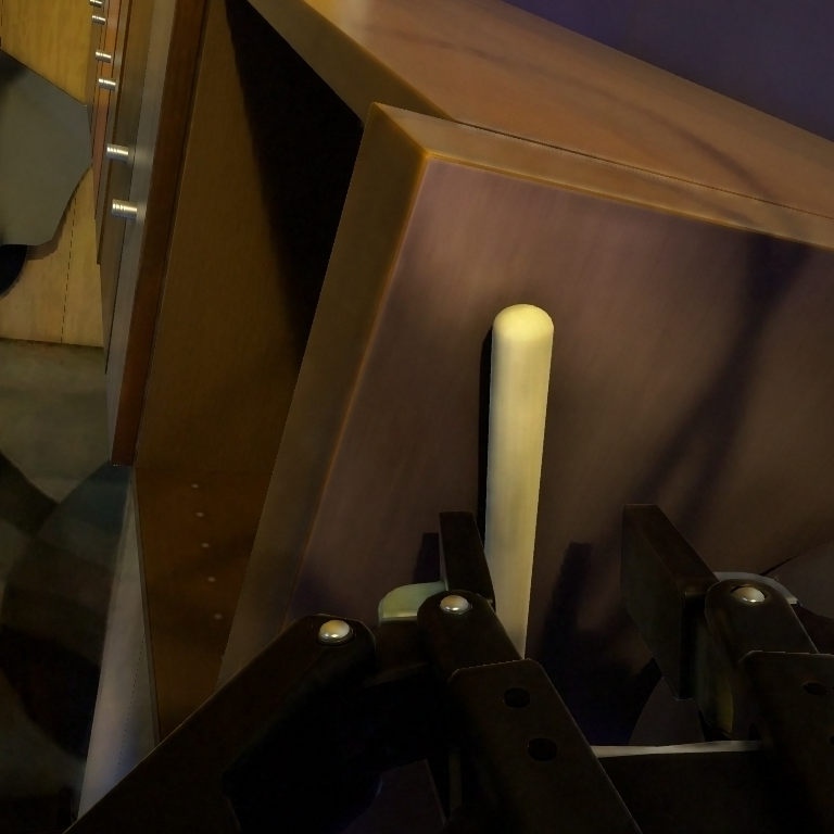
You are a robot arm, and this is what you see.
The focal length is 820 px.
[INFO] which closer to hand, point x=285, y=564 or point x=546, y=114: point x=285, y=564
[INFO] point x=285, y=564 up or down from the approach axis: down
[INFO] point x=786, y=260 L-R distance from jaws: 2.0 inches to the right
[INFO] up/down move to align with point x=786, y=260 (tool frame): 2.3 inches up
